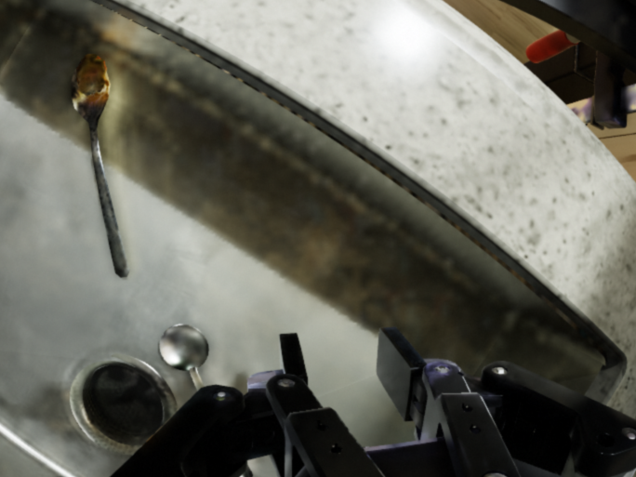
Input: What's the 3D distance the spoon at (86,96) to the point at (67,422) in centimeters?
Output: 30.2 cm.
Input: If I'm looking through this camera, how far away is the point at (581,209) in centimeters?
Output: 20.8 cm.
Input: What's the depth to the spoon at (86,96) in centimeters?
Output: 30.2 cm.
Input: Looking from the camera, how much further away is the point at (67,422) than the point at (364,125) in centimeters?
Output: 14.6 cm.
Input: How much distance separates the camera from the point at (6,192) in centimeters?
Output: 30.8 cm.
